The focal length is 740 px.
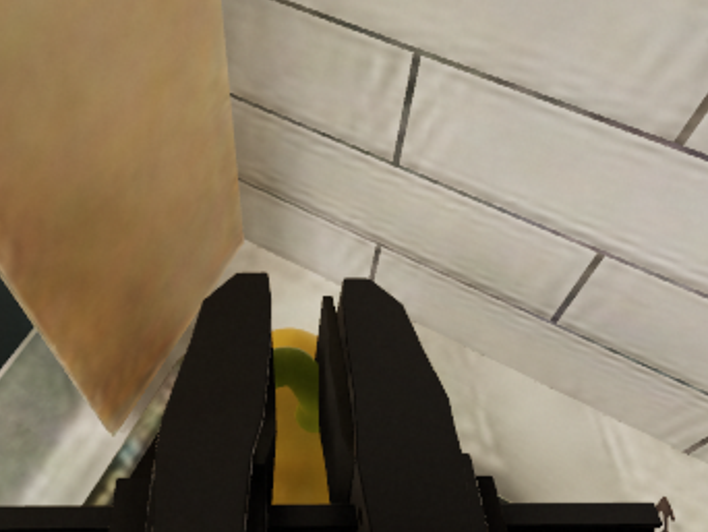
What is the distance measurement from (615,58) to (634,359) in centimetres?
9.6

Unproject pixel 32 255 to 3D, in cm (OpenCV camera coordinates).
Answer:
(-6.0, -0.2, 13.3)

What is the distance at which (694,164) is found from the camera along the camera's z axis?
5.54 inches

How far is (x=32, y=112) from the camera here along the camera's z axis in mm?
114

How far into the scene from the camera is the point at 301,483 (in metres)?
0.142

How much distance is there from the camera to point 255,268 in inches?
9.64

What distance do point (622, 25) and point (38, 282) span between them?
0.374ft

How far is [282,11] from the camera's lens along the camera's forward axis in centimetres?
15.3

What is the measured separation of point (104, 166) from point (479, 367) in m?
0.137

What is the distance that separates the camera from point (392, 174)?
0.183 metres

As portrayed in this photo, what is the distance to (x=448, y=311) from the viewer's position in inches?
8.87

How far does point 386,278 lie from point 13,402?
4.64 inches

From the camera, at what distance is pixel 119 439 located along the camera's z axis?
0.214 m

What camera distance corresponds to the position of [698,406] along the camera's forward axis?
20.6cm

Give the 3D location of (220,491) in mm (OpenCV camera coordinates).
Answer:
(-17, 29, 97)

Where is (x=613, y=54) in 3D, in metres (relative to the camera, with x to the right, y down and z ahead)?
(0.043, -0.036, 0.128)
